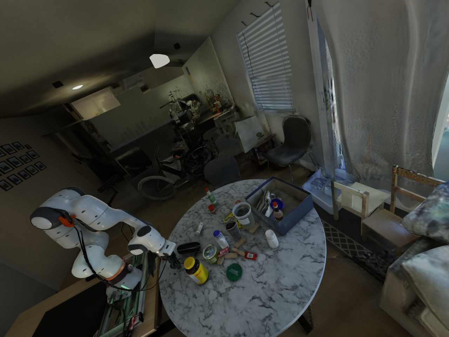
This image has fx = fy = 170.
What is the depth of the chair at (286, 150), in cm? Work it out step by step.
True span ≈ 52.8 cm
Endpoints: (265, 154), (308, 147)
Span in pixels = √((308 - 265)² + (154 - 147)²) = 44 px
Distance from the camera = focal length · true span / span in pixels = 170 · 52.8 / 44 = 204.0 cm
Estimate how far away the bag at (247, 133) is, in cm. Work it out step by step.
True span ≈ 46.9 cm
Endpoints: (237, 119), (256, 144)
Span in pixels = √((256 - 237)² + (144 - 119)²) = 31 px
Distance from the camera = focal length · true span / span in pixels = 170 · 46.9 / 31 = 257.2 cm
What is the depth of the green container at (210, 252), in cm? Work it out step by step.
True span ≈ 10.2 cm
Endpoints: (205, 247), (217, 260)
Span in pixels = √((217 - 205)² + (260 - 247)²) = 18 px
Distance from the camera = focal length · true span / span in pixels = 170 · 10.2 / 18 = 96.3 cm
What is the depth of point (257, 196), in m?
1.175
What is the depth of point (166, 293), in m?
0.924
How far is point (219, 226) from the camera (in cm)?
116.0
